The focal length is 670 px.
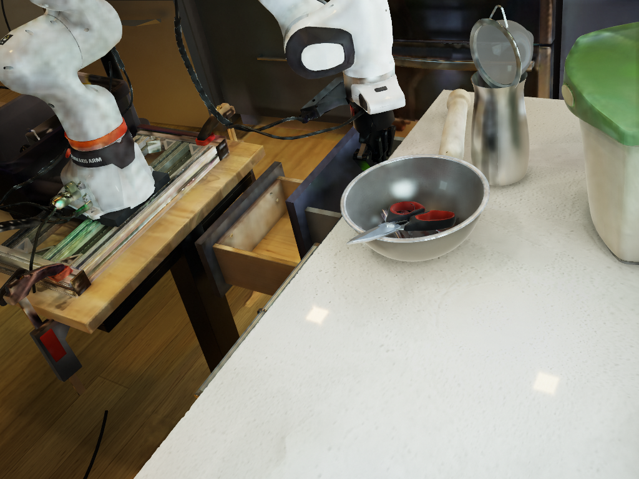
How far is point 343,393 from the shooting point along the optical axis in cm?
76.2

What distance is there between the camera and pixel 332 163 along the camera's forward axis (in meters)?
1.235

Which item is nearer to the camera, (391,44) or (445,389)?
(445,389)

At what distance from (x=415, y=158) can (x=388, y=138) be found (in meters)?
0.282

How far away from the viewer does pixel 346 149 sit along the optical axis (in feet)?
4.167

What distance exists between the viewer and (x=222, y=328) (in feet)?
5.184

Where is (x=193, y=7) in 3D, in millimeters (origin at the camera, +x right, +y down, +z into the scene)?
(-549, -1010, 2917)

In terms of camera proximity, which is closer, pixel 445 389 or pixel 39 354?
pixel 445 389

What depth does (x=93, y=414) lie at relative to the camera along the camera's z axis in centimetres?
201.9

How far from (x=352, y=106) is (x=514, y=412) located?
2.086 ft

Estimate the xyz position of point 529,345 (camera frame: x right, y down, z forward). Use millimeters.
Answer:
(240, 121, 767)

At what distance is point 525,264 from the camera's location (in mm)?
870

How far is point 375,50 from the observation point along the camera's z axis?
1068 mm

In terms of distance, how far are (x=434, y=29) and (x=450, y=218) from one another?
1.612 metres

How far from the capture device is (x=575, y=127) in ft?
3.591

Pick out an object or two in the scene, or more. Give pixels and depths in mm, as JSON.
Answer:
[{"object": "strainer", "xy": [495, 58], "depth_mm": 964}, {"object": "red handled utensil", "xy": [420, 216], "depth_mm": 915}, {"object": "tall metallic container", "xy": [493, 149], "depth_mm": 966}, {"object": "wooden rolling pin", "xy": [455, 145], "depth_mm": 1044}]

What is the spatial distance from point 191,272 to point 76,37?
0.521 meters

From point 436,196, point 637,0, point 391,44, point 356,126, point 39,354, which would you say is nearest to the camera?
point 436,196
